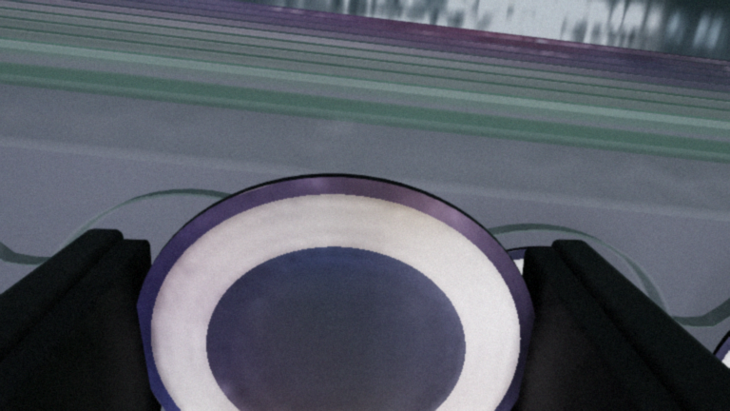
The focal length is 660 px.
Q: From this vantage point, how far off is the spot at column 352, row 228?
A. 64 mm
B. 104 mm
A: A. 64 mm
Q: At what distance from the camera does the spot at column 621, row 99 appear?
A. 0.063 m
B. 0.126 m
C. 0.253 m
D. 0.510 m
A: B. 0.126 m
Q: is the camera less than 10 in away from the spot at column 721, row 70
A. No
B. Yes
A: B. Yes
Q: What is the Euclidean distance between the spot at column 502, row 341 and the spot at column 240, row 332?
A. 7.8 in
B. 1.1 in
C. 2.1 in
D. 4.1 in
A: B. 1.1 in
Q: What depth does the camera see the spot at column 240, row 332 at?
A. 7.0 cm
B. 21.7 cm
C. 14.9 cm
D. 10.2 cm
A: A. 7.0 cm
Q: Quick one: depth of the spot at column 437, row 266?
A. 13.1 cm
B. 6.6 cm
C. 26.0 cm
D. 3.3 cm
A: B. 6.6 cm
